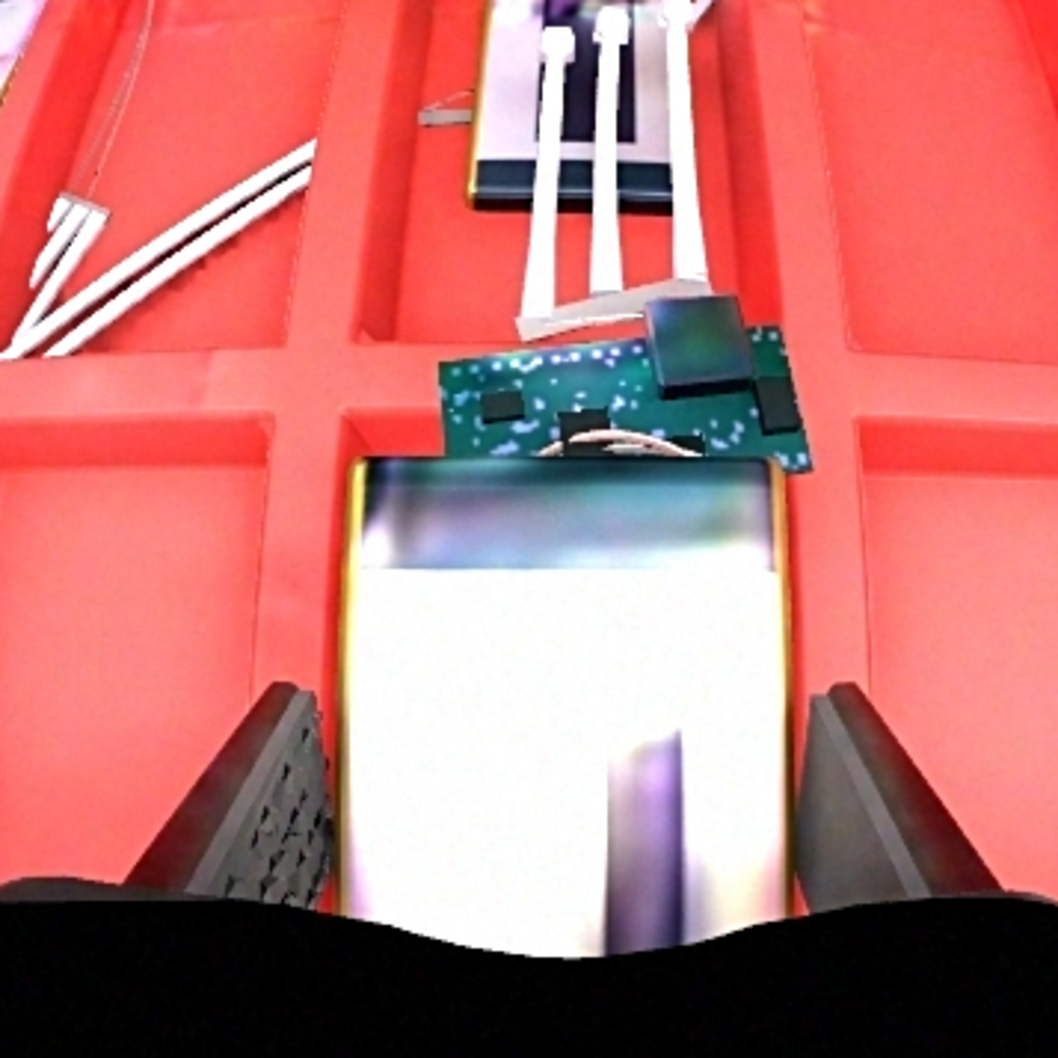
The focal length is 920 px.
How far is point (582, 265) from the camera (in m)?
0.218
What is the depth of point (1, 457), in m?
0.200
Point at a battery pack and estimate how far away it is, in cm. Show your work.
Pixel: (520, 671)
Edges: (353, 463), (784, 483)
Span in the image = √((784 - 353)² + (483 - 463)²) = 431 px
True span ≈ 5.6 cm
Distance from the camera = focal length · true span / span in the image = 920 · 5.6 / 431 = 12.0 cm
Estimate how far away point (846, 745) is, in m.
0.095
